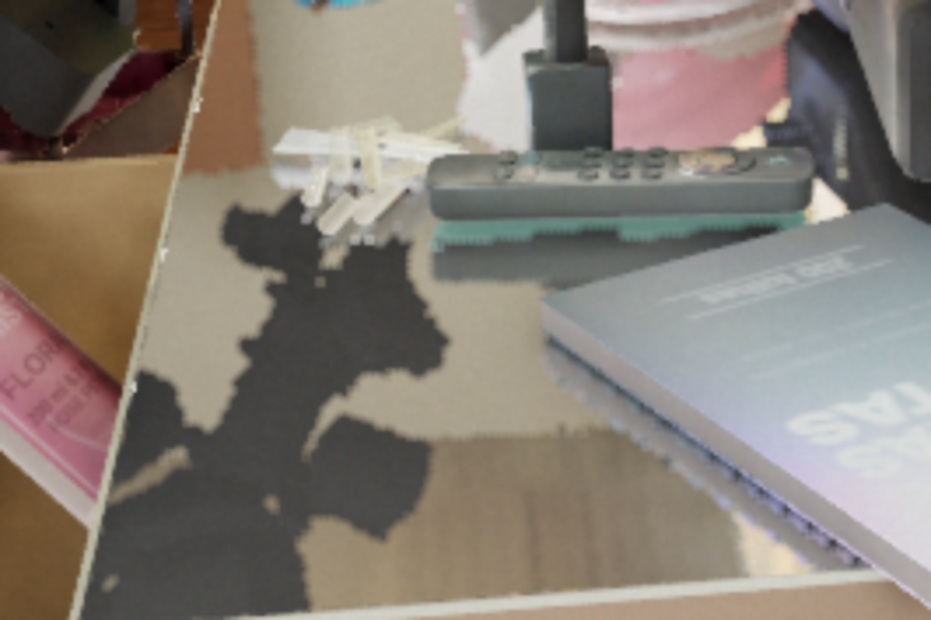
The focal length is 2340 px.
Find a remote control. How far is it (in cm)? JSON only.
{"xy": [652, 194], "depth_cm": 85.4}
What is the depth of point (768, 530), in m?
0.658
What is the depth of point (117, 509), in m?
0.675
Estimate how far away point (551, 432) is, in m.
0.715
